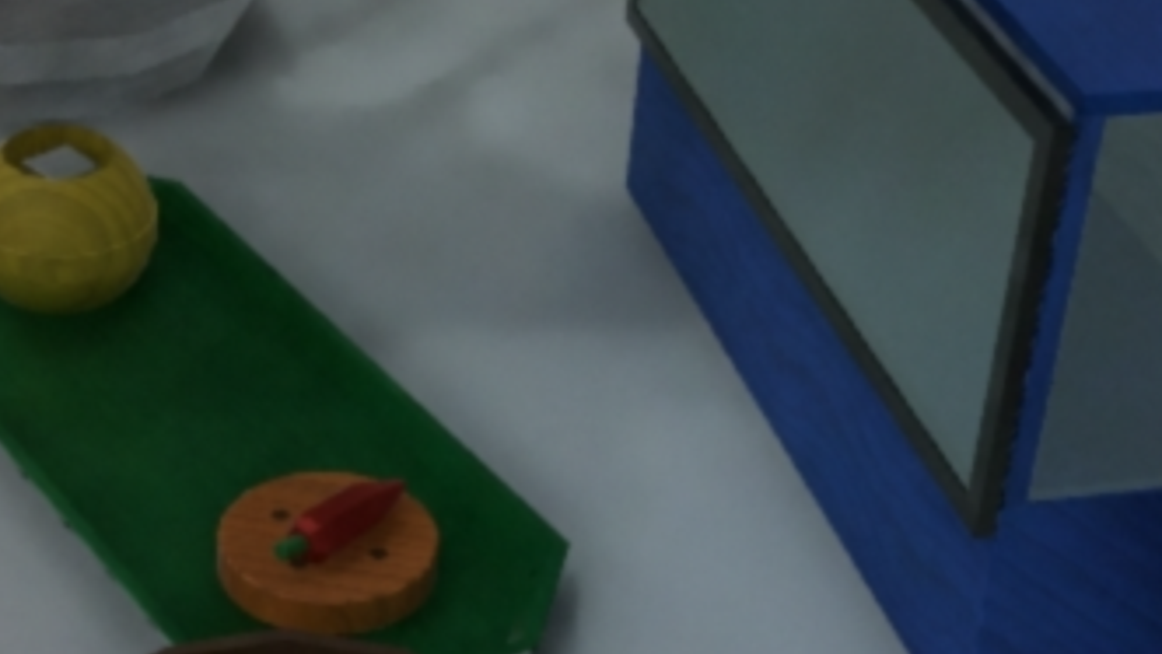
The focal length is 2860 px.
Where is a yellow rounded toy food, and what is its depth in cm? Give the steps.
Location: (50, 225)
Opposite edges: (59, 126), (59, 314)
Size in pixels = 314 - 126 = 188 px
Actual size ≈ 3.7 cm
Depth = focal length * actual size / size in pixels = 2860 * 3.7 / 188 = 56.3 cm
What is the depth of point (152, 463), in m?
0.493
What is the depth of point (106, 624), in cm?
46.1
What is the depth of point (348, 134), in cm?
60.9
